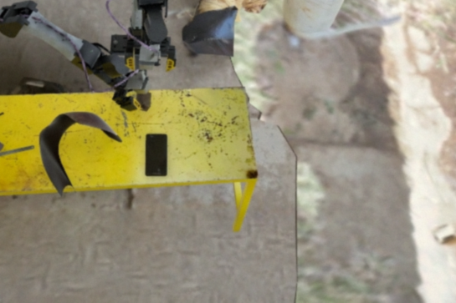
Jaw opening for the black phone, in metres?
0.07
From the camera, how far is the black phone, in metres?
2.25
